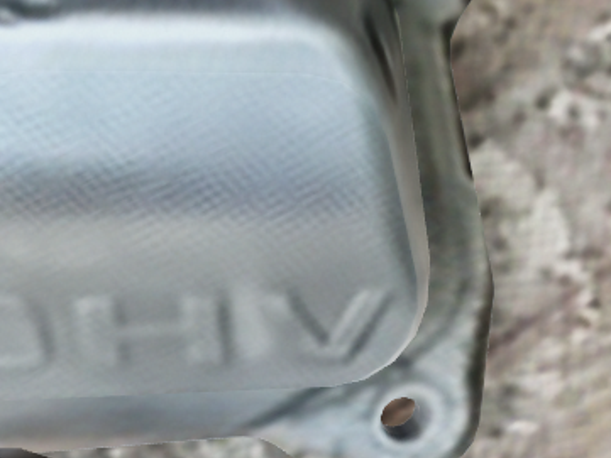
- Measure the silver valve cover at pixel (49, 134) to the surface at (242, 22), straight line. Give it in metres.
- My estimate is 0.030 m.
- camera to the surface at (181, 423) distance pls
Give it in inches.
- The camera is 10.8 in from the surface at (181, 423).
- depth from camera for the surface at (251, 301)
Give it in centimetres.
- About 24.6 cm.
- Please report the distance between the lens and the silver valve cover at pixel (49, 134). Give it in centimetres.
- Estimated at 23.3 cm.
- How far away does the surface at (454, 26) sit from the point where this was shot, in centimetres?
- 26.5 cm or so.
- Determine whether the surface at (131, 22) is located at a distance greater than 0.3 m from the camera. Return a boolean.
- false
